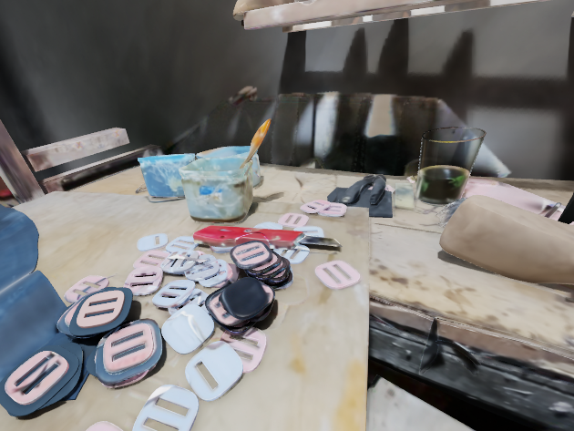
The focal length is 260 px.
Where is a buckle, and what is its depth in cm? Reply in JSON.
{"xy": [262, 253], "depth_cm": 29.4}
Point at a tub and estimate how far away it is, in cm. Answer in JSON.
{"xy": [225, 188], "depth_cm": 38.2}
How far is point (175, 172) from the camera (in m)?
0.509
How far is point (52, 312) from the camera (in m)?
0.273
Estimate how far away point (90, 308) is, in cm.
25.4
